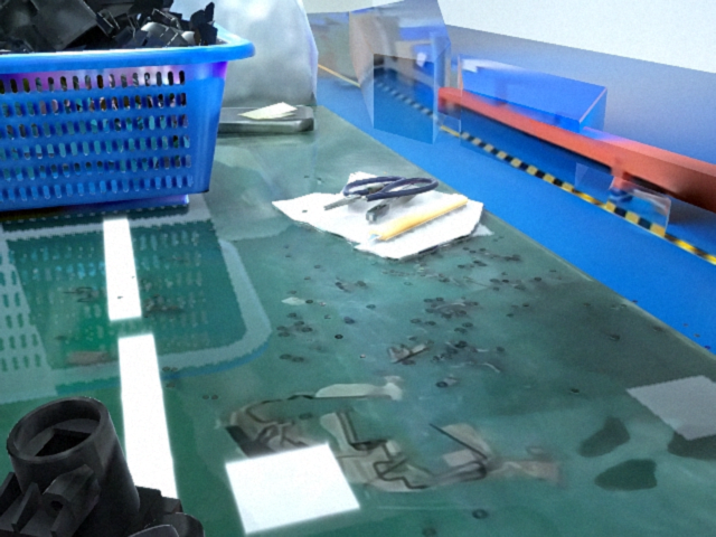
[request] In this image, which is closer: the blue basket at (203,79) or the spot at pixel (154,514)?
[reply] I'd say the spot at pixel (154,514).
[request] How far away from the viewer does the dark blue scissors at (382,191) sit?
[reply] Close to 58.6 cm.
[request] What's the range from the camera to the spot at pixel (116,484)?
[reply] Somewhere near 20.4 cm.
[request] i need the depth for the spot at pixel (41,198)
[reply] Approximately 56.4 cm.
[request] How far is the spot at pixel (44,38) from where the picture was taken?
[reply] 55.4 cm.
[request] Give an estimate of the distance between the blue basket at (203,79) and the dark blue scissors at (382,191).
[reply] Roughly 15.0 cm in a straight line.
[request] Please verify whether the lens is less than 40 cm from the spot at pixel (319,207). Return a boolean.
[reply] False
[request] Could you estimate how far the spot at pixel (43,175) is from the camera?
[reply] Roughly 64.7 cm from the viewpoint.
